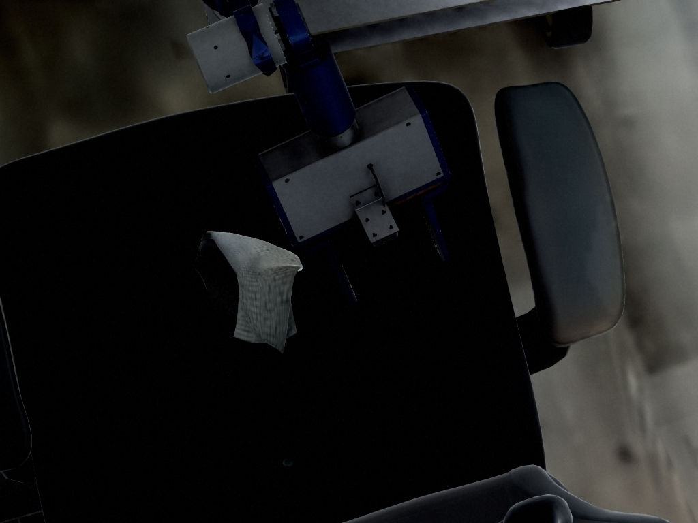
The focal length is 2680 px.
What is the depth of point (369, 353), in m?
2.637
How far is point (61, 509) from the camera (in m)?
2.588
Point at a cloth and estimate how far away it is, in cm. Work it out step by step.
Pixel: (246, 270)
Edge pixels: (235, 321), (265, 241)
Size in pixels = sqrt((265 - 235)^2 + (321 - 241)^2) = 85 px
Real size ≈ 8.7 cm
Distance = focal length * real size / size in pixels = 2680 * 8.7 / 85 = 274.3 cm
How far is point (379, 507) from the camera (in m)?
2.605
